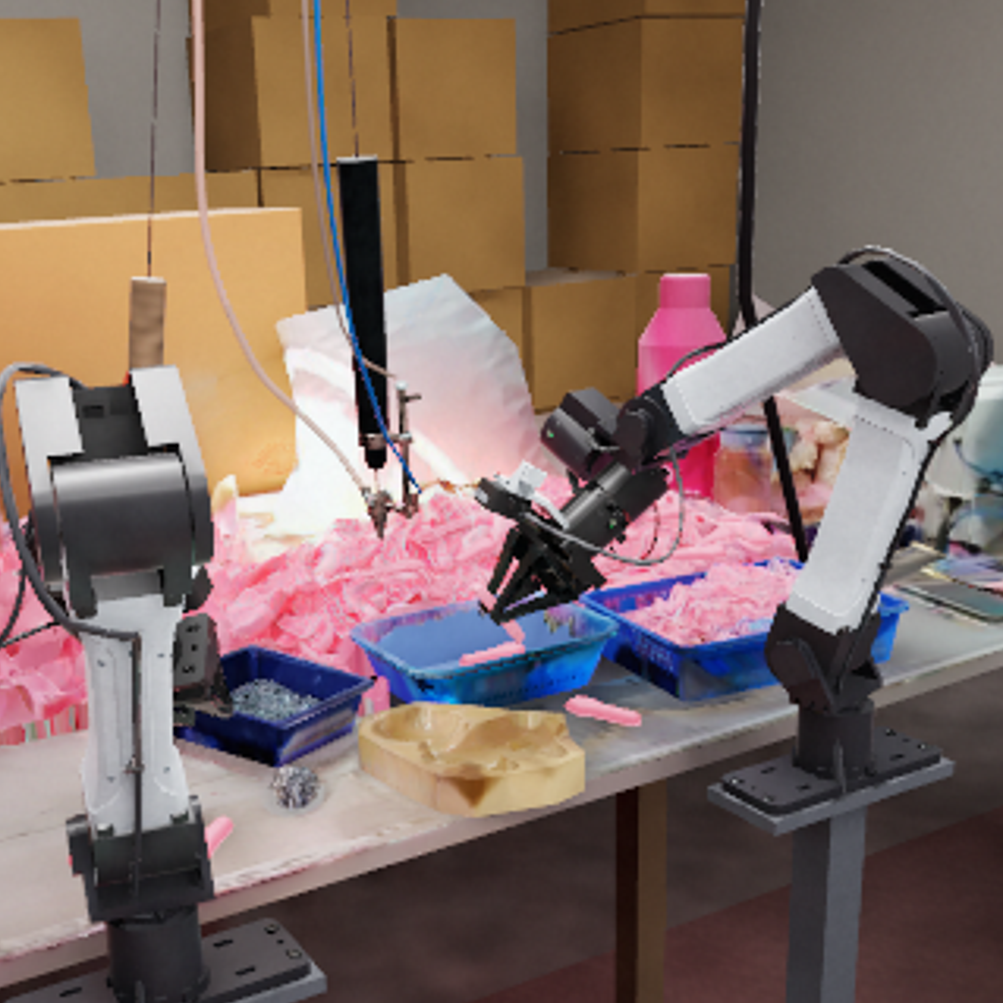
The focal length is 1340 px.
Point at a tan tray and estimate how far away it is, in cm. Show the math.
Pixel: (495, 743)
Opposite edges: (358, 753), (584, 769)
Apparent size = sqrt((584 - 358)^2 + (769 - 753)^2) = 227 px
Real size ≈ 20.7 cm
Distance from the camera = focal length * real size / apparent size = 1340 * 20.7 / 227 = 122.2 cm
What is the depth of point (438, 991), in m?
2.098
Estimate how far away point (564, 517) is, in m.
1.249
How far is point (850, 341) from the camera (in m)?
1.016
